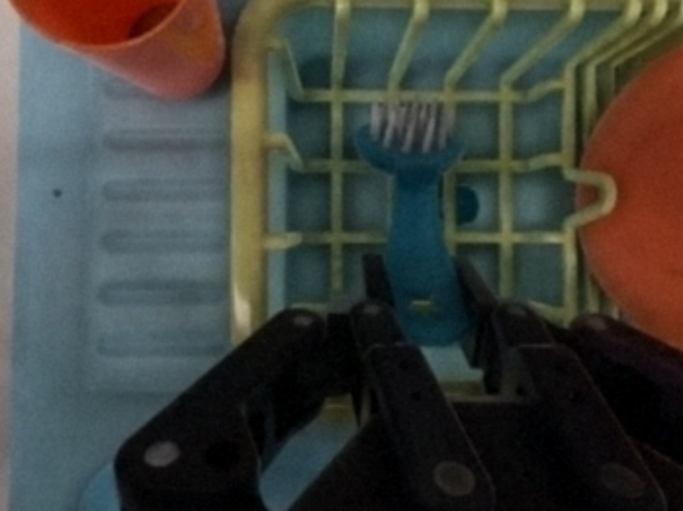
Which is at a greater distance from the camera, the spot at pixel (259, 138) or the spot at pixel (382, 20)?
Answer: the spot at pixel (382, 20)
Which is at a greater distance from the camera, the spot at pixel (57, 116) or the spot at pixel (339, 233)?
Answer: the spot at pixel (339, 233)
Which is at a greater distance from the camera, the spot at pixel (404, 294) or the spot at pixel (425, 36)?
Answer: the spot at pixel (425, 36)
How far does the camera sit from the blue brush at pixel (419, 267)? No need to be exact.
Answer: 16cm
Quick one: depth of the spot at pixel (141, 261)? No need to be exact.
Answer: 15cm
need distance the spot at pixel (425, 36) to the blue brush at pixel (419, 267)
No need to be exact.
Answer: 9cm
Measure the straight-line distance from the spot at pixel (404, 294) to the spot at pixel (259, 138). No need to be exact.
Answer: 7cm
